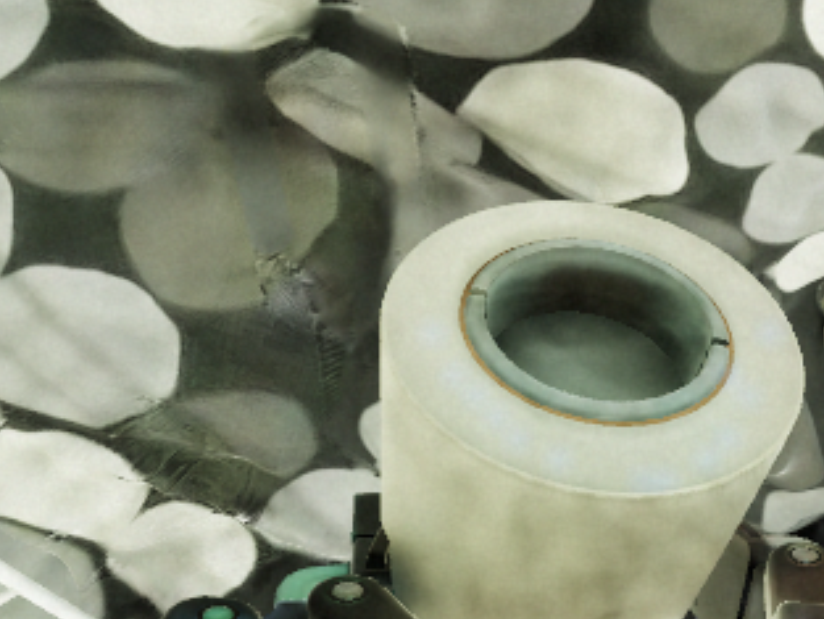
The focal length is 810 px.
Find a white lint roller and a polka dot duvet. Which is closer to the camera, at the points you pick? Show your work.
White lint roller: pixel (633, 377), depth ≈ 12.0 cm
Polka dot duvet: pixel (298, 88), depth ≈ 29.2 cm
Depths: 12.0 < 29.2
Closer: white lint roller
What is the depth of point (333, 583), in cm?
11.5
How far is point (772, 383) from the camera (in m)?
0.103
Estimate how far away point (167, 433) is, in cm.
37.9
